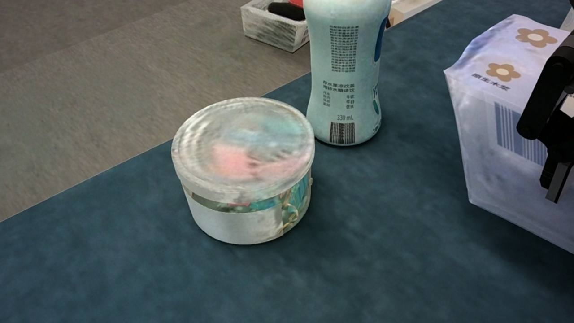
Prompt: From this vantage point, how far off is pixel 563,189? Reply in plain English.
Response: Around 276 millimetres.

Prompt: What's the camera's distance to pixel 358,27? Reply in plain English.
Response: Its depth is about 362 millimetres.

Prompt: Compared with pixel 325,122, is pixel 184,182 closer to the camera?
Response: Yes.

